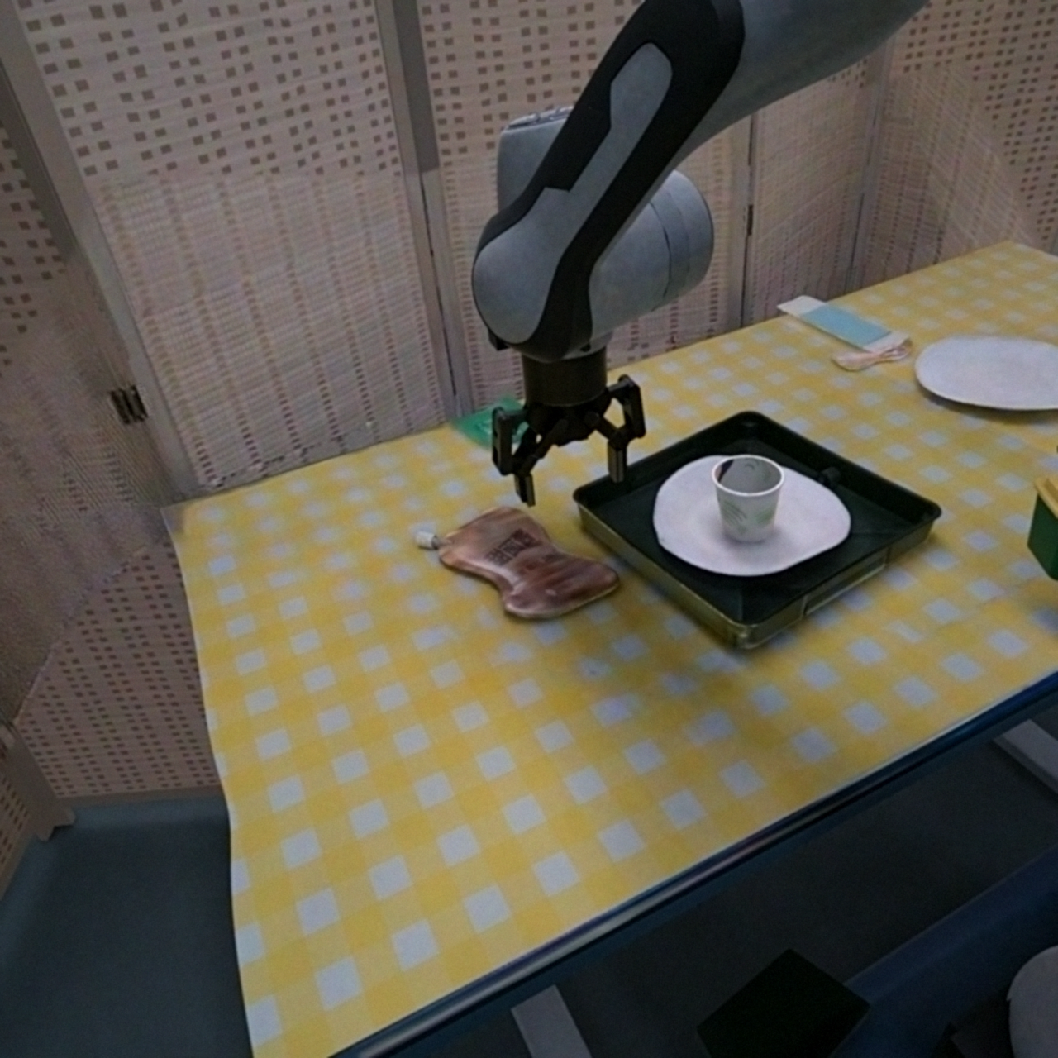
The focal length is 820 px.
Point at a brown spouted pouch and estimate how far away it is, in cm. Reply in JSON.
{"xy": [530, 580], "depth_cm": 82.9}
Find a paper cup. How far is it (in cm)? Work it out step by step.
Pixel: (745, 521)
Edge pixels: (748, 455), (748, 541)
Apparent size = 541 - 455 = 86 px
True size ≈ 8.9 cm
Depth = focal length × true size / apparent size = 820 × 8.9 / 86 = 84.9 cm
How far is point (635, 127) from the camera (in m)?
0.416
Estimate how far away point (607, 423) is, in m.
0.753
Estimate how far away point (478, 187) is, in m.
1.208
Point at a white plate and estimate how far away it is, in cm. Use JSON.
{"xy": [979, 371], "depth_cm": 108.9}
